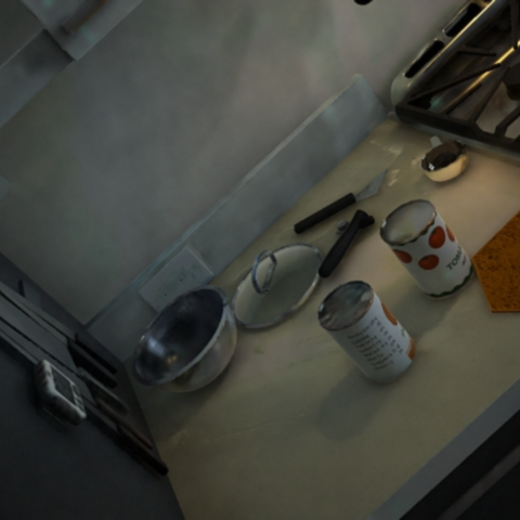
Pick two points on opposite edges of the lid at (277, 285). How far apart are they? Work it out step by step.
True size ~ 10.2 cm
Edges: (251, 268), (303, 302)
Size in the image = sqrt((303 - 251)**2 + (302 - 268)**2) = 62 px
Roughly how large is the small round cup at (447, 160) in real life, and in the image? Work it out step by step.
True size ~ 6.8 cm
Edges: (424, 155), (466, 165)
Size in the image = sqrt((466 - 424)**2 + (165 - 155)**2) = 43 px
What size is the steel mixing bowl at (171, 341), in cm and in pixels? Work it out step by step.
True size ~ 17.4 cm
Edges: (147, 385), (228, 304)
Size in the image = sqrt((228 - 147)**2 + (385 - 304)**2) = 115 px
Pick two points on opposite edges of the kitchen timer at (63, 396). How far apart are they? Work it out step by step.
True size ~ 8.3 cm
Edges: (33, 371), (86, 415)
Size in the image = sqrt((86 - 33)**2 + (415 - 371)**2) = 69 px
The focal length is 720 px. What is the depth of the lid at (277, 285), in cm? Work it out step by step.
Depth = focal length * true size / size in the image = 720 * 10.2 / 62 = 118.5 cm
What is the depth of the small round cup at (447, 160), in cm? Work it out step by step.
Depth = focal length * true size / size in the image = 720 * 6.8 / 43 = 113.9 cm
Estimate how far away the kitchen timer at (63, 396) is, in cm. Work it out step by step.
Depth = focal length * true size / size in the image = 720 * 8.3 / 69 = 86.6 cm
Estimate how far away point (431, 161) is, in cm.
112.4
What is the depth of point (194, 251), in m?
1.31
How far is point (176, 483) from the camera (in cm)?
101.6
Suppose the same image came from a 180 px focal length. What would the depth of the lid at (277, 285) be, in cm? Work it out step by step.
Depth = focal length * true size / size in the image = 180 * 10.2 / 62 = 29.6 cm
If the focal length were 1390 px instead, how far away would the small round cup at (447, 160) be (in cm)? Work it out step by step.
Depth = focal length * true size / size in the image = 1390 * 6.8 / 43 = 219.8 cm
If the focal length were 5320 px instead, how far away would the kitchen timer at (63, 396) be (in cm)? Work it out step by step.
Depth = focal length * true size / size in the image = 5320 * 8.3 / 69 = 639.9 cm
